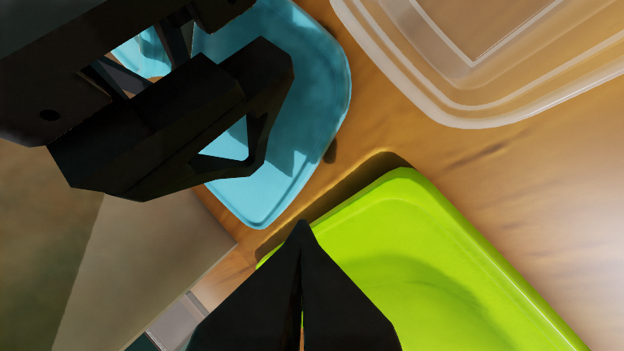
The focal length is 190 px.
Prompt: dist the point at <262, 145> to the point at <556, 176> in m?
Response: 0.130

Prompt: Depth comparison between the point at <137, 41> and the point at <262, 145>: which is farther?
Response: point at <137, 41>

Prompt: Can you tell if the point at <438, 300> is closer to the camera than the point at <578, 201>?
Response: no

